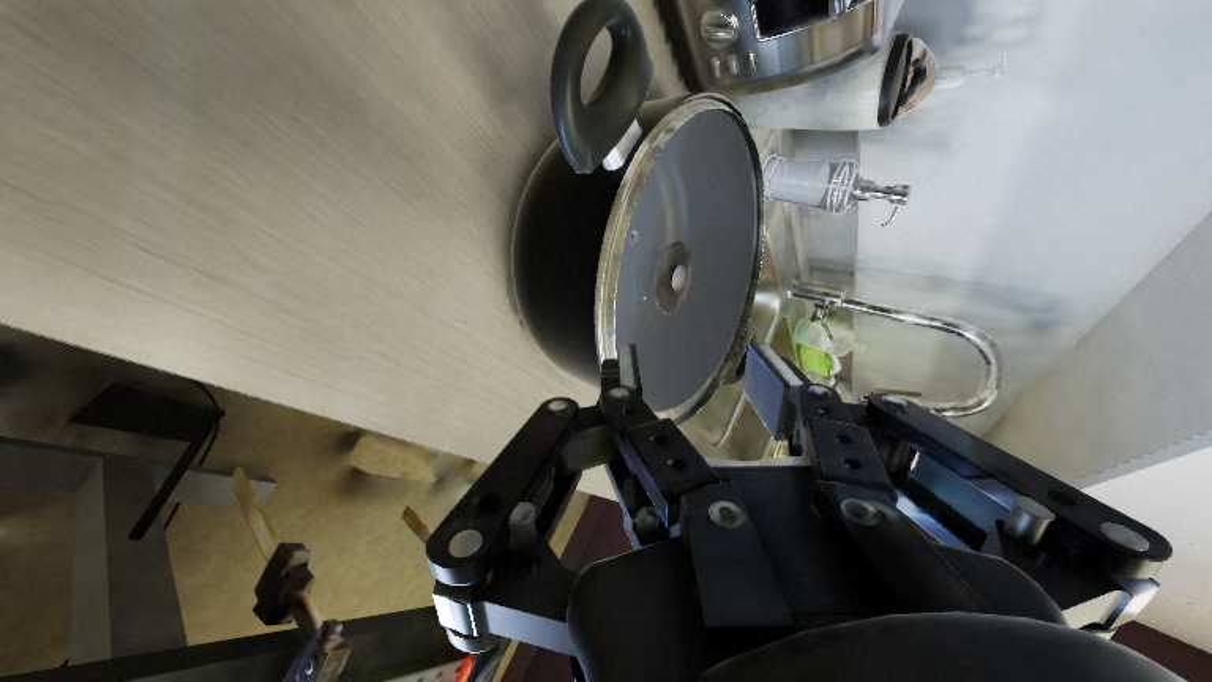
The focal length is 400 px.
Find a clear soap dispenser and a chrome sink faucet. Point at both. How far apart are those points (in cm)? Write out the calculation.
Clear soap dispenser: pixel (843, 188), depth: about 56.6 cm
Chrome sink faucet: pixel (822, 303), depth: about 87.8 cm
Offset in the image plane: about 19.2 cm
Depth offset = 87.8 - 56.6 = 31.2 cm
Distance = sqrt(offset in the image plane^2 + depth offset^2) = sqrt(19.2^2 + 31.2^2) = 36.6 cm
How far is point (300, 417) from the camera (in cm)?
107.2
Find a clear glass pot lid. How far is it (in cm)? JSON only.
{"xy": [673, 277], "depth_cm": 32.3}
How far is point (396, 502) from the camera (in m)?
1.355
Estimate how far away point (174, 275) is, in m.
0.178
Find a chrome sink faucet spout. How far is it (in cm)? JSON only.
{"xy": [988, 344], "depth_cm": 70.3}
